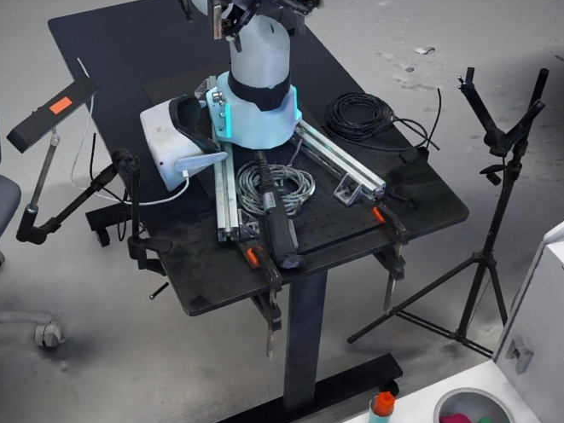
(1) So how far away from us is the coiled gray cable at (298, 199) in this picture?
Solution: 1.49 m
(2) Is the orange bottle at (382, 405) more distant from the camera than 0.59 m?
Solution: yes
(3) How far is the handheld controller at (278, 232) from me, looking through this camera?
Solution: 1.40 m
